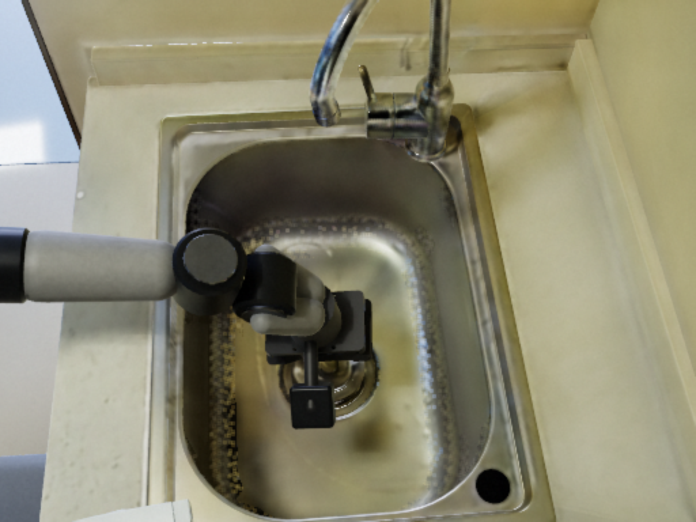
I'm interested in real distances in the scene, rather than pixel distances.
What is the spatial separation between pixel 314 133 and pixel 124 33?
0.238 metres

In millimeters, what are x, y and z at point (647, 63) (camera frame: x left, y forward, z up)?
(-294, 820, 194)

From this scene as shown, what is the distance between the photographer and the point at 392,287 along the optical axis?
1057 mm

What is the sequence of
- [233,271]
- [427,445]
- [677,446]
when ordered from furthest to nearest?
[427,445]
[677,446]
[233,271]

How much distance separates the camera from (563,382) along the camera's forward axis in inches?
31.42

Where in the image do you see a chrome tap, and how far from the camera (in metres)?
[427,106], 0.856 metres

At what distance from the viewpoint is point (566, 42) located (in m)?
0.968

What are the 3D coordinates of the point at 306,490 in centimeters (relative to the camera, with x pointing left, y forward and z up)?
(4.6, 92.5, -25.4)

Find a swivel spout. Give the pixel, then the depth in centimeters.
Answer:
[344, 25], 60.7 centimeters

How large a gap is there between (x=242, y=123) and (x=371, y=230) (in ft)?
0.775

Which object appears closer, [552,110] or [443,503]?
[443,503]

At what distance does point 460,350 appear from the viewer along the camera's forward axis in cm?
90.6

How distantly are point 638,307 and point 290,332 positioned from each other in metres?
0.350

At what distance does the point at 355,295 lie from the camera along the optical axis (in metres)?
0.863

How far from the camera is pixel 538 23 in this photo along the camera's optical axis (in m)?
0.958

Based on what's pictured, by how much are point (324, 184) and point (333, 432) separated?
29.7 cm

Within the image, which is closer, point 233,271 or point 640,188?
point 233,271

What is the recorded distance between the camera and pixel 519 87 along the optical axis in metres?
0.986

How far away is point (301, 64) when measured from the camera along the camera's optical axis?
3.148ft
